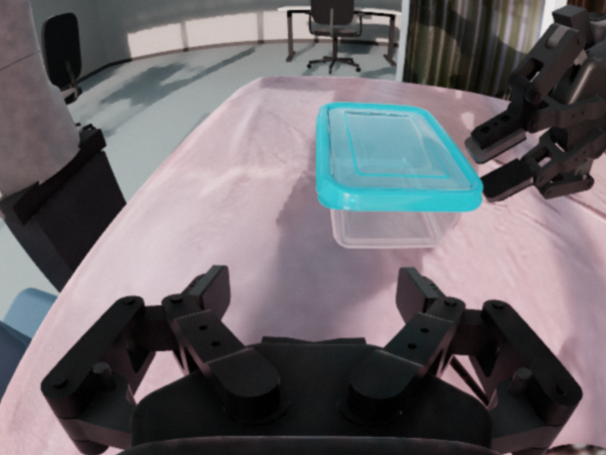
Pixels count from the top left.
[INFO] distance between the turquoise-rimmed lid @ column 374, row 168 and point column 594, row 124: 0.166 m
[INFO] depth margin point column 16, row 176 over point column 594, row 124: 0.097 m
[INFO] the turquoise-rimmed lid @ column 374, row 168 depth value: 0.177 m
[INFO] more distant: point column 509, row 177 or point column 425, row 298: point column 509, row 177
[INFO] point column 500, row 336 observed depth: 0.076 m
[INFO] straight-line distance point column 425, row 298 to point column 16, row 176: 0.395 m
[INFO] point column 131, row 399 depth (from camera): 0.063 m
